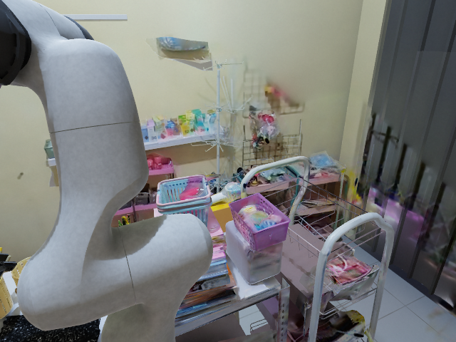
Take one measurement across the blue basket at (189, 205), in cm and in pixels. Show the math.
Physical size ≈ 12.5 cm
Opposite edges: (158, 209), (211, 200)
Size in the image = √((211 − 158)² + (209 − 200)²) = 54 px
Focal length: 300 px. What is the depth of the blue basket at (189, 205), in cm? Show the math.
Distance = focal length × physical size ÷ size in the image = 300 × 12.5 ÷ 54 = 69.4 cm
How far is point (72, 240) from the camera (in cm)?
35.5
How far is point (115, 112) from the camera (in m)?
0.36
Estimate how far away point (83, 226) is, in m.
0.35
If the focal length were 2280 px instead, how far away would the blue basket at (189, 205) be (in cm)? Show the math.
Distance = focal length × physical size ÷ size in the image = 2280 × 12.5 ÷ 54 = 527.8 cm
